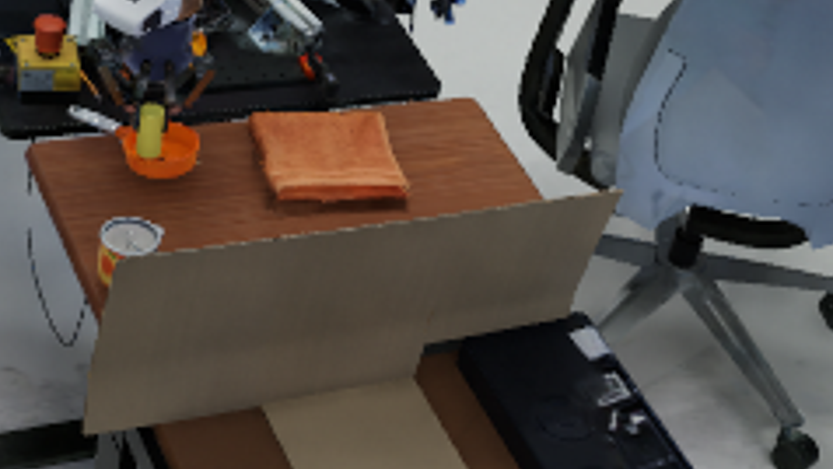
width across the orange folded towel near column 288, row 155 - 0.17 meters
distance from the cardboard sheet near column 358, row 449 to the black rectangular slab near column 614, row 435 - 0.30 meters
dist the emergency stop button near column 43, row 78 to the orange folded towel near column 288, row 155 - 0.33 meters
